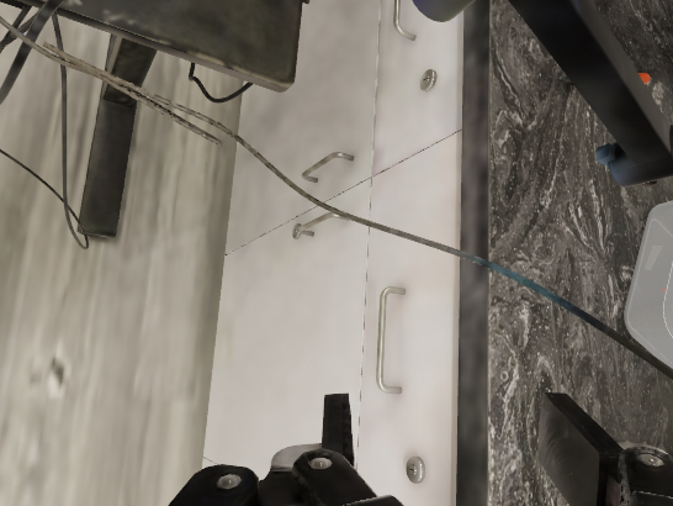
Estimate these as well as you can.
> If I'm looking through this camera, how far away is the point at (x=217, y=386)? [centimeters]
Close to 105.4 centimetres.
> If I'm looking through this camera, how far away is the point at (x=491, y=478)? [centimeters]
Close to 42.7 centimetres.
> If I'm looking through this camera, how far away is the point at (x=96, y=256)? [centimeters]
Close to 113.6 centimetres.
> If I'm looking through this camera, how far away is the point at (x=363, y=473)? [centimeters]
Close to 58.7 centimetres.
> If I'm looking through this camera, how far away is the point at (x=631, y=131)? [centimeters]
Close to 25.9 centimetres.
